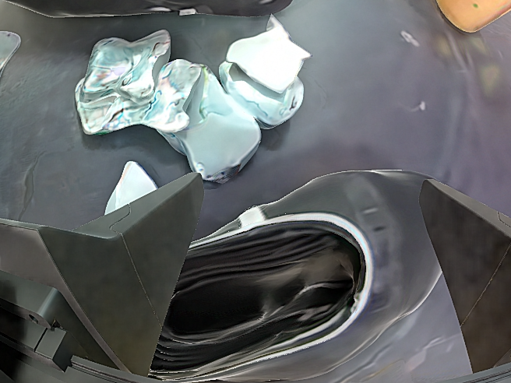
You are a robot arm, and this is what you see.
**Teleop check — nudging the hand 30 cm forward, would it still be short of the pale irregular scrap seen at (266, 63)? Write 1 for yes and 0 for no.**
0

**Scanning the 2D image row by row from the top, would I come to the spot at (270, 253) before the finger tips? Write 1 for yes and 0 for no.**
0

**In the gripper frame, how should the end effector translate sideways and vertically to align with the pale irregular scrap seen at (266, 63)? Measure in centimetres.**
left 3.0, up 3.1

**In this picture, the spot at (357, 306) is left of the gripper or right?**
right

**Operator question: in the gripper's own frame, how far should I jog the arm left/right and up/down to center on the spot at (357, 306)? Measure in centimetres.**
right 4.1, down 12.3

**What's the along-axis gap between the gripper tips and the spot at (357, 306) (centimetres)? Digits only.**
3.7

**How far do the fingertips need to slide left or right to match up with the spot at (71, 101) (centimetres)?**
left 20.1

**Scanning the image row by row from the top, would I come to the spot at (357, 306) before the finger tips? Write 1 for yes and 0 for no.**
0

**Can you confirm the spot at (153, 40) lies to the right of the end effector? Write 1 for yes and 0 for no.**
0

